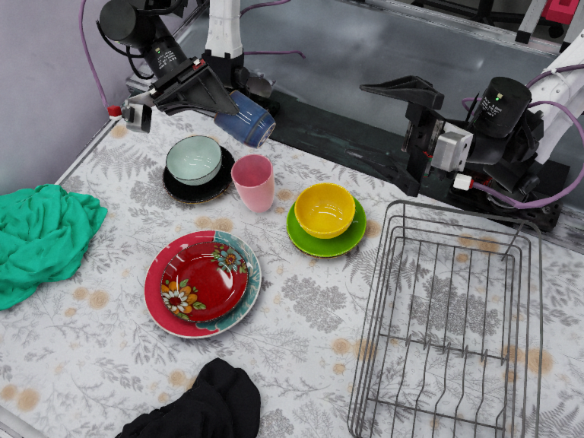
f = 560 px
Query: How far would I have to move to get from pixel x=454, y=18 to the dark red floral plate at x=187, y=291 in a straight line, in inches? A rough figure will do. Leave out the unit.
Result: 36
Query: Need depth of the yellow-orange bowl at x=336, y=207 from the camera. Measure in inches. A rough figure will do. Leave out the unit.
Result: 42
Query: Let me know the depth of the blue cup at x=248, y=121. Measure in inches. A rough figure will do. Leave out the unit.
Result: 34
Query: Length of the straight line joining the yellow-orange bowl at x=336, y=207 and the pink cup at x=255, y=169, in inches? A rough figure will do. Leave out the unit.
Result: 7
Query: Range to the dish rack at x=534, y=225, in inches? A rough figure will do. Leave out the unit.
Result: 36
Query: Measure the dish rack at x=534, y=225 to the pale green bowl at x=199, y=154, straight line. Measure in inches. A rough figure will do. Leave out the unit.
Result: 26
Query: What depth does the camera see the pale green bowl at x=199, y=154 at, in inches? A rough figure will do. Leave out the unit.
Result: 46
